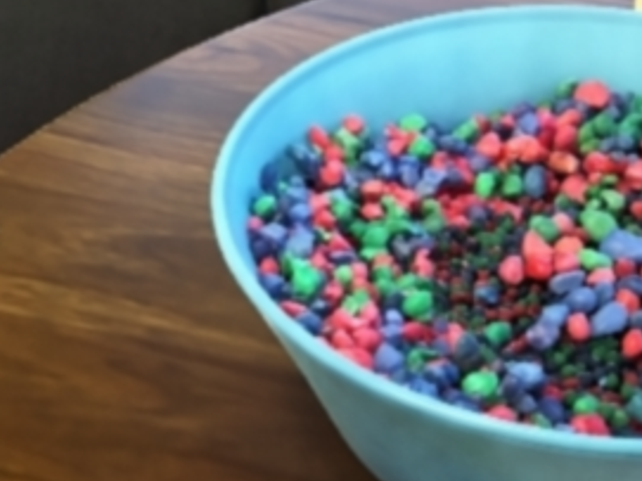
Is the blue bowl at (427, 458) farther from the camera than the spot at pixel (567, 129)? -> Nope
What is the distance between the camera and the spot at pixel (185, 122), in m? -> It's 0.489 m away.
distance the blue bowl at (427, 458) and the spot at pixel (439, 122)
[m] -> I'd say 0.132 m.
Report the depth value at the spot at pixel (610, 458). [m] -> About 0.271 m from the camera.
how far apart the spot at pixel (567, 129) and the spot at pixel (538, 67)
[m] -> Around 0.024 m.
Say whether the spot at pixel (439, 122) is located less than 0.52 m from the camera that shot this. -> Yep
